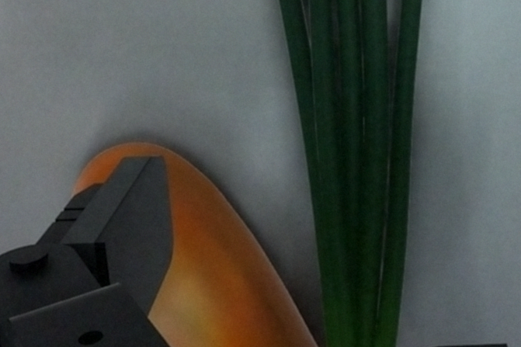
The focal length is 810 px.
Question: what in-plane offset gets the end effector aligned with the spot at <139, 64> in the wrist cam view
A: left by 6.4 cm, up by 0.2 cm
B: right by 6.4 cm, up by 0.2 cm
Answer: A

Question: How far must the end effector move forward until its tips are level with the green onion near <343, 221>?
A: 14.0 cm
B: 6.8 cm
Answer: B

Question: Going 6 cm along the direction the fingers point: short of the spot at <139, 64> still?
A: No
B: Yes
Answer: B

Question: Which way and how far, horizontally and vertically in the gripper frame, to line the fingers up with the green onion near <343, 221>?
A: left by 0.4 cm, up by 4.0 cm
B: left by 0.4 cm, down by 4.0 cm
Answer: B

